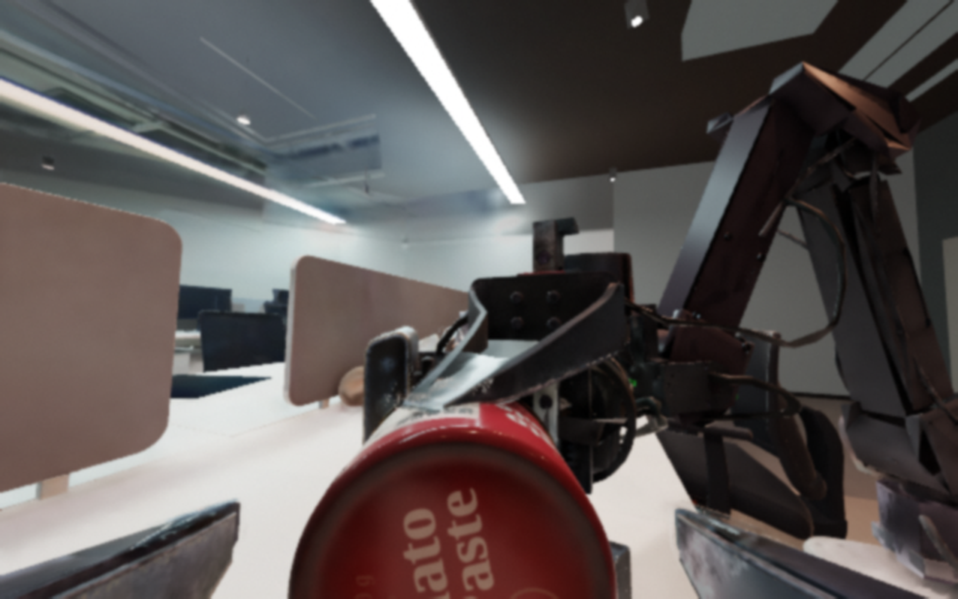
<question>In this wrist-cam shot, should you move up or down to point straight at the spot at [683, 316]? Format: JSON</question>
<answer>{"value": "up"}</answer>
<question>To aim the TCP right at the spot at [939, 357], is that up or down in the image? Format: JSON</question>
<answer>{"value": "up"}</answer>
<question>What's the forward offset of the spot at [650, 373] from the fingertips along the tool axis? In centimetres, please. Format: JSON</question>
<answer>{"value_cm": 15.5}</answer>
